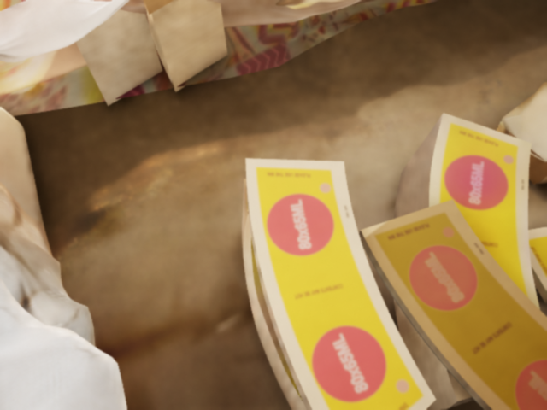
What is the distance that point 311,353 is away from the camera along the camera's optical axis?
0.283 m

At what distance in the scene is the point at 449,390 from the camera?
0.993ft

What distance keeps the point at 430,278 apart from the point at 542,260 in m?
0.161

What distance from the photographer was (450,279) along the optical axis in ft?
1.007

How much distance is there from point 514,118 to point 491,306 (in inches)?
7.67

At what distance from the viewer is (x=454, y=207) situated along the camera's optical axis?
0.324 m

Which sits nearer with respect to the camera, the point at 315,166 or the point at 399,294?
the point at 399,294

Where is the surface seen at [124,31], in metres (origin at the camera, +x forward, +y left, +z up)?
(0.428, 0.112, 0.130)

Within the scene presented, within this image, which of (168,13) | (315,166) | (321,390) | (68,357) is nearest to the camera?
(68,357)

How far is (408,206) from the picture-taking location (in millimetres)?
399

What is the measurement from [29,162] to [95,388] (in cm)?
37.9

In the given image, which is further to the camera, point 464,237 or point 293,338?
point 464,237

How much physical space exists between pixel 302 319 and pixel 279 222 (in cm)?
5.4

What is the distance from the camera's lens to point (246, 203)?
34.2 cm

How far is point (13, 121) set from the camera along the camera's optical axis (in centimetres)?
46.7

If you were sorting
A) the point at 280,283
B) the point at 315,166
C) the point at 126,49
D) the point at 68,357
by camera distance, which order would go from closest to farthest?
the point at 68,357, the point at 280,283, the point at 315,166, the point at 126,49

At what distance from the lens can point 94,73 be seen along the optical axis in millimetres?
446

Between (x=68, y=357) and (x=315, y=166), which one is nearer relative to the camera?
(x=68, y=357)

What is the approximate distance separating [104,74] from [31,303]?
0.235 m

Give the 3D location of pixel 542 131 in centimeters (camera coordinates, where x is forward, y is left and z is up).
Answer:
(42.8, -20.1, 5.5)

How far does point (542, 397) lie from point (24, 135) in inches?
16.38

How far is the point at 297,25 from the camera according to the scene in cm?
51.2

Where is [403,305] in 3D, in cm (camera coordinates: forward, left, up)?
(30.4, -6.9, -5.3)
